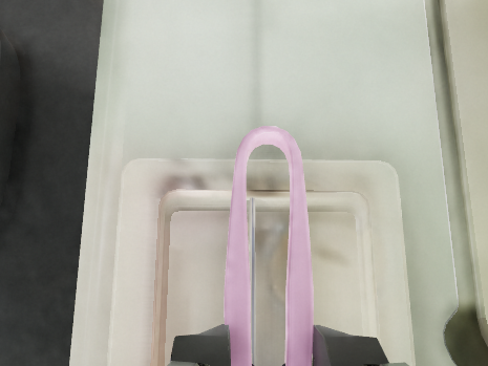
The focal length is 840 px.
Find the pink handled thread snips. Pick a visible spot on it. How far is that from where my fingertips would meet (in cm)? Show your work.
Where the fingertips would meet: pixel (267, 335), depth: about 22.6 cm
Pink handled thread snips: pixel (237, 300), depth: about 22.3 cm
Forward = object depth - fingertip depth = 22.3 - 22.6 = -0.3 cm
Right of the fingertips: about -0.8 cm
Down from the fingertips: about -1.0 cm
Total distance = sqrt(forward^2 + right^2 + down^2) = sqrt((-0.3)^2 + (-0.8)^2 + (-1.0)^2) = 1.3 cm
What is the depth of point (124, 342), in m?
0.249
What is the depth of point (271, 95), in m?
0.292
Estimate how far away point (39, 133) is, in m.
0.792
